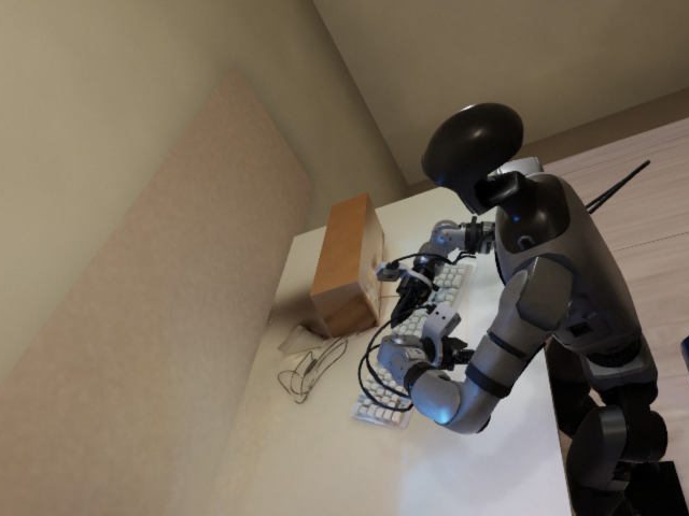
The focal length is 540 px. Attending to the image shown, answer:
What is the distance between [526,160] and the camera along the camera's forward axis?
3.048 ft

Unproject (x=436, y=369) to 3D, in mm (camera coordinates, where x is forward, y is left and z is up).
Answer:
(853, -144, -174)

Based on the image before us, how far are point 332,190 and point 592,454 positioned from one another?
4.808 feet

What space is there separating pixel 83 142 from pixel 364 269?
0.661 metres

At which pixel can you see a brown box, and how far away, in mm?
(357,294), 1220 mm

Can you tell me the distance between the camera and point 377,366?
117.0cm

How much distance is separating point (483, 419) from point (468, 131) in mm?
389

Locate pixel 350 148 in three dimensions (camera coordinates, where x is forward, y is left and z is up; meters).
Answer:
(2.532, -0.028, 0.510)

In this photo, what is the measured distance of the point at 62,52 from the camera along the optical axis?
44.18 inches

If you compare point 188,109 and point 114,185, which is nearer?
point 114,185

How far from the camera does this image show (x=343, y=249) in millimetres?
1311

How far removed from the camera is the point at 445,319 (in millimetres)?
964

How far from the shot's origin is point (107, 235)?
3.587 ft

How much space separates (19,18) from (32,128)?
23.5 centimetres

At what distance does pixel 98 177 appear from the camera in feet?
3.658

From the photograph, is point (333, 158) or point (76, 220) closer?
point (76, 220)

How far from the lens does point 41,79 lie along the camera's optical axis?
3.457ft

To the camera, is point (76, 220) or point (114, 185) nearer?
point (76, 220)
